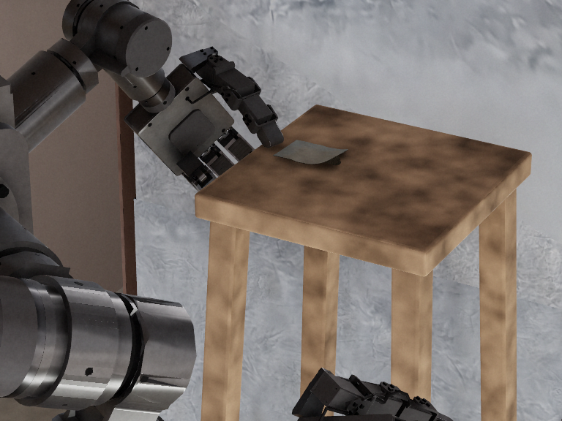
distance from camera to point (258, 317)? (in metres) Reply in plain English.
Close to 2.80m.
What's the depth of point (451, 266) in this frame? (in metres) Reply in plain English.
I'd estimate 2.60m.
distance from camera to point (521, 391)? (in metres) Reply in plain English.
Approximately 2.62m.
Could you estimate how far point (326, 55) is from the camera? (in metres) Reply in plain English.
Point (326, 55) sits about 2.56m away.
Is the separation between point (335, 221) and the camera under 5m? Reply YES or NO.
YES
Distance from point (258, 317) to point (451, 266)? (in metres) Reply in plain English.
approx 0.33m
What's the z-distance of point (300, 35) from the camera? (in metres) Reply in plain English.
2.57m, roughly.
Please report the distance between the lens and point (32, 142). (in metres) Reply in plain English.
Depth: 2.06m.
